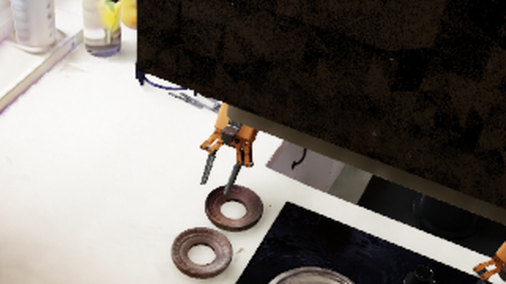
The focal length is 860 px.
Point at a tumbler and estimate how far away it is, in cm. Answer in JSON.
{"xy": [38, 27], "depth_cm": 197.7}
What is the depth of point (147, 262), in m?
1.66
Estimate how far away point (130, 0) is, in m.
2.10
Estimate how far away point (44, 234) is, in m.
1.69
